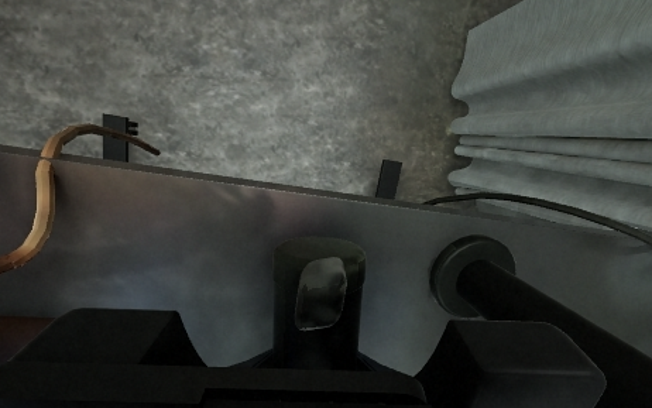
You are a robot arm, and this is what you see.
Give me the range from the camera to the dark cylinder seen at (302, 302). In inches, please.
3.6 inches

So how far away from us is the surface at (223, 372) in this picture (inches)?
1.5 inches

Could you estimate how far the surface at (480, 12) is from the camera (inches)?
41.5 inches

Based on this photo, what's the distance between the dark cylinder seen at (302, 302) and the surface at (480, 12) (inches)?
51.7 inches

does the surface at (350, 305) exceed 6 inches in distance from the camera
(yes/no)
no

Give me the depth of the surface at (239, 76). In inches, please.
40.2 inches

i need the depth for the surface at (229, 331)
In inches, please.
6.5 inches

